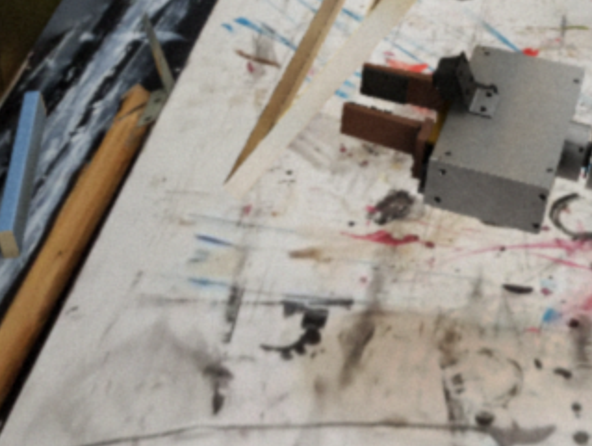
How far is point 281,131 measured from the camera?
105.4 centimetres

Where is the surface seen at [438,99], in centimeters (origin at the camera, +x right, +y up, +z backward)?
(10.7, 9.3, -102.0)

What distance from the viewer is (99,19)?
1.538 m

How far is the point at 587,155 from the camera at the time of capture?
972 millimetres

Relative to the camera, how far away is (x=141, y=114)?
1.342 meters

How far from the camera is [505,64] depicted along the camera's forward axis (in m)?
1.017

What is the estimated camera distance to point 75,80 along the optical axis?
1.450 metres

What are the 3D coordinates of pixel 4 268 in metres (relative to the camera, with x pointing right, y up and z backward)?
(-0.271, -0.043, -1.233)

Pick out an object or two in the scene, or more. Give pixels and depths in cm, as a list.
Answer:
- blue rectangular bar (6, 238): 122.7 cm

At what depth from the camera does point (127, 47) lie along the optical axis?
148.8 cm

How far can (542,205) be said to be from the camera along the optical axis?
93.0cm
